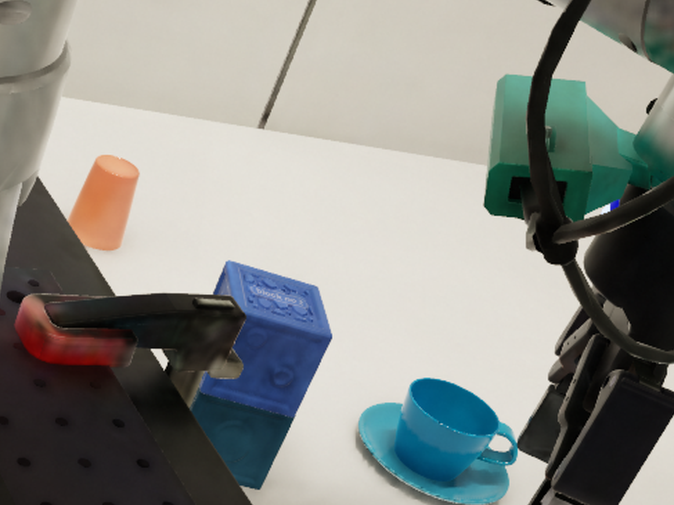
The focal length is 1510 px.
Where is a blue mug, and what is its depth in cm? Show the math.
Position in the image: (453, 435)
Opposite edges: (398, 417), (517, 456)
Size in the image = √((517 - 398)² + (456 - 417)²) = 125 px
Actual size ≈ 7.5 cm
Depth = focal length · actual size / size in the image = 1510 · 7.5 / 125 = 90.6 cm
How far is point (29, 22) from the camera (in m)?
0.401
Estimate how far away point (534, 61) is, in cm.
135.8
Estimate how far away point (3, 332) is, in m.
0.630
